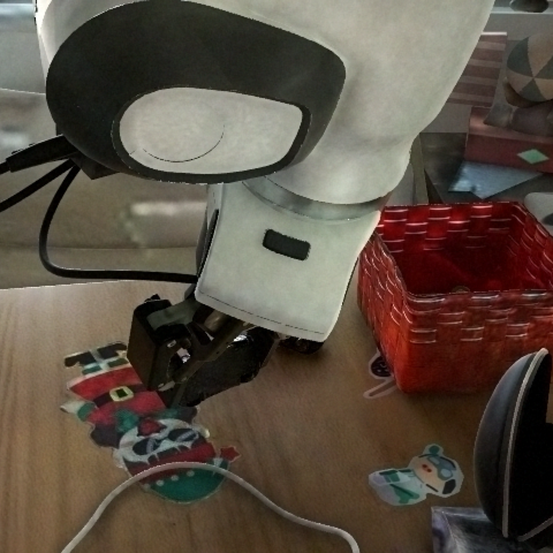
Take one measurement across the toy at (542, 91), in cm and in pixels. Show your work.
Actual size: about 22.6 cm
Edges: (532, 35), (550, 137)
Size in pixels = sqrt((550 - 532)^2 + (137 - 35)^2) = 104 px
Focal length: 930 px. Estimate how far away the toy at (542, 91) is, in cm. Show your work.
Depth = focal length * actual size / size in pixels = 930 * 22.6 / 104 = 202.1 cm
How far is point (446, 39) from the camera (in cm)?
34.9
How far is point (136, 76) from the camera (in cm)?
32.3
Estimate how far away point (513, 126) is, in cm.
205.3
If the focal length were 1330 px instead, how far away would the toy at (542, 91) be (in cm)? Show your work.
Depth = focal length * actual size / size in pixels = 1330 * 22.6 / 104 = 289.0 cm
